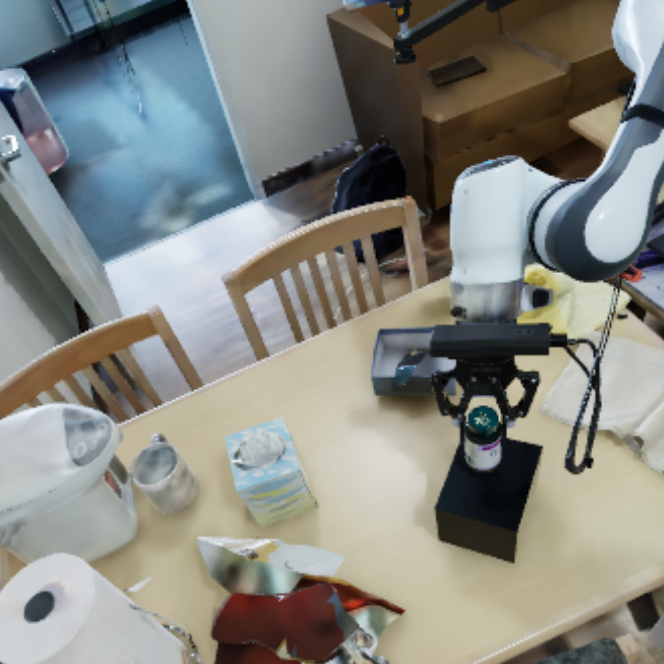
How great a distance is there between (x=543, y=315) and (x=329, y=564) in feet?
2.206

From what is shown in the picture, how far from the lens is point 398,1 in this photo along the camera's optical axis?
1140mm

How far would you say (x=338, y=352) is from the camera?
4.152 feet

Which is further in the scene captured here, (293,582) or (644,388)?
(644,388)

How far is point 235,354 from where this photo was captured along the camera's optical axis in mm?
2471

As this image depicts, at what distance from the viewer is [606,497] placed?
0.917 metres

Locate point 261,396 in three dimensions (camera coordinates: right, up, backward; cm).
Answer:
(-14.7, -14.3, -121.9)

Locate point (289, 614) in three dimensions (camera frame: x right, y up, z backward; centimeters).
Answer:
(-5.9, -39.0, -75.5)

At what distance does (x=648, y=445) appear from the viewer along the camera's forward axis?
937 millimetres

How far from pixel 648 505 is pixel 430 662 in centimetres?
41.7

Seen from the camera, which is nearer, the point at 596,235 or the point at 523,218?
the point at 596,235

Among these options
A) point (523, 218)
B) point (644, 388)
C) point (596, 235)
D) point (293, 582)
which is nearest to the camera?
point (596, 235)

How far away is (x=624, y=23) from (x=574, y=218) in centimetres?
22.4

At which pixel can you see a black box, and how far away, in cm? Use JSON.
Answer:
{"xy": [501, 503], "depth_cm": 82.7}

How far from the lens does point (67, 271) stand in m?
2.045

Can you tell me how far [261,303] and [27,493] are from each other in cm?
184.6

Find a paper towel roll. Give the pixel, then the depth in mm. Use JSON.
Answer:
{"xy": [97, 624], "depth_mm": 643}

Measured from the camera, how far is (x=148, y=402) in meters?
2.372

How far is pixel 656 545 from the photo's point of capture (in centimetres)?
84.7
